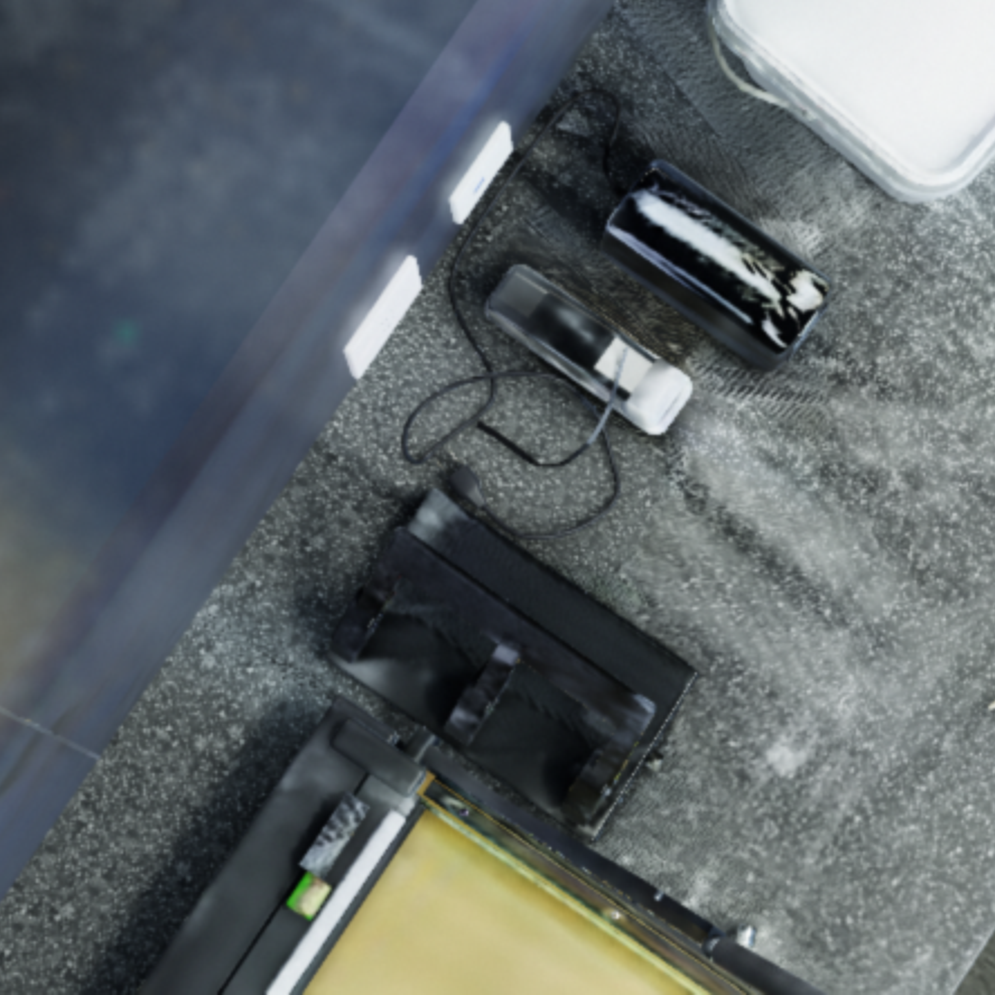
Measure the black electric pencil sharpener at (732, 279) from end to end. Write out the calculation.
Physical size ≈ 17.1 cm
Opposite edges: (623, 200), (808, 334)
Size in pixels = √((808 - 623)² + (334 - 200)²) = 228 px
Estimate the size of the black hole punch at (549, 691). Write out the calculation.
Physical size ≈ 26.6 cm
Opposite edges: (374, 569), (658, 767)
Size in pixels = √((658 - 374)² + (767 - 569)²) = 346 px
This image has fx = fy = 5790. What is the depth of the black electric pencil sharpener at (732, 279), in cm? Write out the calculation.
Depth = focal length · physical size / size in pixels = 5790 · 17.1 / 228 = 434.3 cm
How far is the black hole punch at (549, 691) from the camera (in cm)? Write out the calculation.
Depth = focal length · physical size / size in pixels = 5790 · 26.6 / 346 = 445.1 cm
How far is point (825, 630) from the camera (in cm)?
435.9
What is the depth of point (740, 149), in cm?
441.4
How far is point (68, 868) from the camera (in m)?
4.331
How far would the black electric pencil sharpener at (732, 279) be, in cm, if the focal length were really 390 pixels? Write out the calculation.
Depth = focal length · physical size / size in pixels = 390 · 17.1 / 228 = 29.3 cm
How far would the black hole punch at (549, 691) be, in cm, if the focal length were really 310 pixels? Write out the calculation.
Depth = focal length · physical size / size in pixels = 310 · 26.6 / 346 = 23.8 cm
